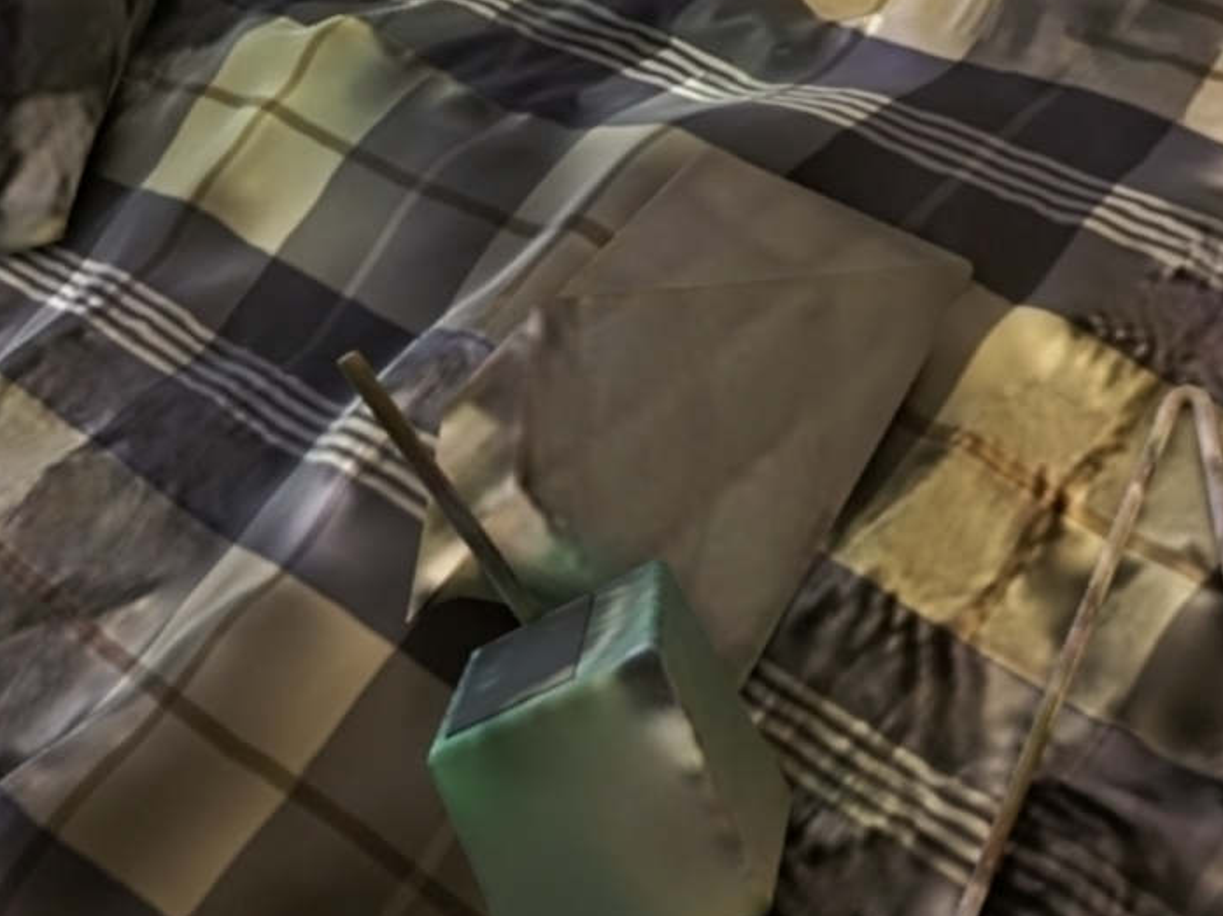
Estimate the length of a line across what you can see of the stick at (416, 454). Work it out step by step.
True size: about 13.8 cm
Edge pixels: (346, 355), (535, 621)
Size in pixels = sqrt((535 - 346)^2 + (621 - 355)^2) = 326 px
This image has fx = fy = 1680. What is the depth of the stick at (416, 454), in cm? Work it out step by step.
Depth = focal length * true size / size in pixels = 1680 * 13.8 / 326 = 71.1 cm
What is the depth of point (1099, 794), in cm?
71.7
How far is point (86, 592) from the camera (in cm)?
92.8
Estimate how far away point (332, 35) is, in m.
1.083
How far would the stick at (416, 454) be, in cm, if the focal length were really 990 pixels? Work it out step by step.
Depth = focal length * true size / size in pixels = 990 * 13.8 / 326 = 41.9 cm
